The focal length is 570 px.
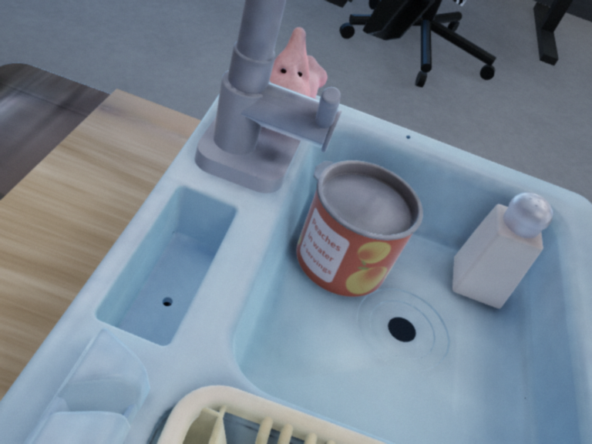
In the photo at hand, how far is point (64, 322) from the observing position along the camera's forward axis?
0.233 m

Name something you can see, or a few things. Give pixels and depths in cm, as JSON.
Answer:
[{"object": "gray faucet knob", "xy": [328, 101], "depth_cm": 26.3}, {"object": "gray faucet spout", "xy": [249, 48], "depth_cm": 27.6}, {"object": "orange can", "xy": [350, 254], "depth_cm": 32.4}, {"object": "pale container", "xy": [499, 264], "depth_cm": 35.2}]

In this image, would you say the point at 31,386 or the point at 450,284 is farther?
the point at 450,284

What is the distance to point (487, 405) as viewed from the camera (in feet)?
1.059

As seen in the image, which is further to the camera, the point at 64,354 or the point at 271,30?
the point at 271,30

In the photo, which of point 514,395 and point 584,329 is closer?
point 584,329

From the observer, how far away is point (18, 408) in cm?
20.5

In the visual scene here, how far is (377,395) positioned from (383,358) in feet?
0.085

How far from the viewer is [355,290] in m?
0.346

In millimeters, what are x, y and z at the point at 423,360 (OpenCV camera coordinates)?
(76, 82, 336)

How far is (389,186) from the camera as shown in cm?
35.7

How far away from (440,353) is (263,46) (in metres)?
0.206

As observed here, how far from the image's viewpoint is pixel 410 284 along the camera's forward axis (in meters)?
0.374

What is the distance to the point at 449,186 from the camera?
390 millimetres

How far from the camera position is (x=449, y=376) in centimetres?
33.1

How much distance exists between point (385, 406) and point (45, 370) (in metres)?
0.175

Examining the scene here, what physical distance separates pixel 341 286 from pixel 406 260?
0.068 meters

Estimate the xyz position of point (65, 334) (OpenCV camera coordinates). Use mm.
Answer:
(-94, 46, 229)
